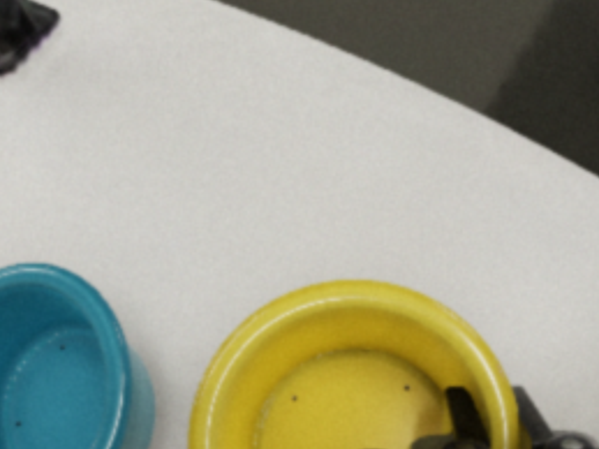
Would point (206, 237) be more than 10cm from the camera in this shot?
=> yes
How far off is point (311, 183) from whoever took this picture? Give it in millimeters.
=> roughly 227mm
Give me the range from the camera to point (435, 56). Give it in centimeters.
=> roughly 103.0cm
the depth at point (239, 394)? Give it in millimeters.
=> roughly 156mm
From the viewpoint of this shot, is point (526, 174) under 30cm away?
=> yes
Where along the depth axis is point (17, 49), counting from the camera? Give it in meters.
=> roughly 0.272m
